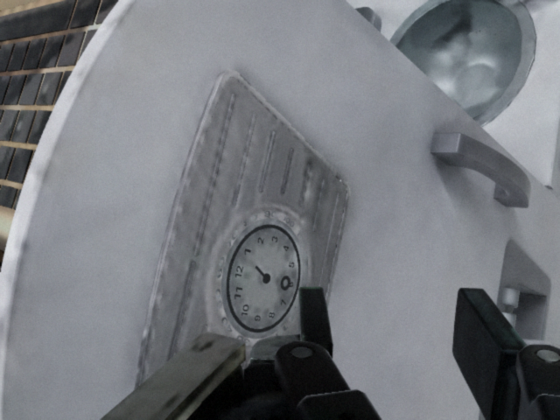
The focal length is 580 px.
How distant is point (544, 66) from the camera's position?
0.52 meters

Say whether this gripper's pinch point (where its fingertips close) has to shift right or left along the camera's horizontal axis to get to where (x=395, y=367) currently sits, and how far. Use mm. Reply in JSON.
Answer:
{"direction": "right", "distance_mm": 30}

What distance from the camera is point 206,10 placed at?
0.645ft

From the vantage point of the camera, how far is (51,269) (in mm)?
161

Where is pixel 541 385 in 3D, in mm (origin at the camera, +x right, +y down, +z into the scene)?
(50, 34, 111)

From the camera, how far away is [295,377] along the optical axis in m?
0.11

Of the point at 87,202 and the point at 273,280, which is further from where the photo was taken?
the point at 273,280

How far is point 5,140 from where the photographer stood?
285 mm

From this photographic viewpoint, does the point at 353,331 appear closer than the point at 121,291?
No

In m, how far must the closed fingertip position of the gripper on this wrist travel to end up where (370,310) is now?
0.12

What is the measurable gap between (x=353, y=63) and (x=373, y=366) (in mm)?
150

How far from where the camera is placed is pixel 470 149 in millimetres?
319

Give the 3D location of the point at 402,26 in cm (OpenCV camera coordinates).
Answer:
(13.4, -20.1, 63.2)

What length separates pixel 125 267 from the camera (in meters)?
0.18

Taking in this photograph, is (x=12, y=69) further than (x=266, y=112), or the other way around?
(x=12, y=69)

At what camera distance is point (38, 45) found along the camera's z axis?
287 millimetres

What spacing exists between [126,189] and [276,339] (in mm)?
71

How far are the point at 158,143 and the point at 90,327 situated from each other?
6.1 cm

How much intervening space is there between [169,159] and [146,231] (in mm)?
25

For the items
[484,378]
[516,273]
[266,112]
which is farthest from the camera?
[516,273]

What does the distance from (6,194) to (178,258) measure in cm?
12.3

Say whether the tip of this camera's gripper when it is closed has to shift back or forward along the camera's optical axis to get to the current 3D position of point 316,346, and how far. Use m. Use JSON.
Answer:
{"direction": "back", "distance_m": 0.046}

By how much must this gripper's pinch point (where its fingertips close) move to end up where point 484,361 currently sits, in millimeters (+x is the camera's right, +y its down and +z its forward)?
(18, 5, -28)

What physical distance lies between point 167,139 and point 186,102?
1.5 centimetres

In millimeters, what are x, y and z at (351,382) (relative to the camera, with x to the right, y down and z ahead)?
(35, 84, 280)

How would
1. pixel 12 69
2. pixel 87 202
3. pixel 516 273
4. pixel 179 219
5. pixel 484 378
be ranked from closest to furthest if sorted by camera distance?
pixel 484 378
pixel 87 202
pixel 179 219
pixel 12 69
pixel 516 273

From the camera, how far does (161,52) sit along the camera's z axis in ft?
0.60
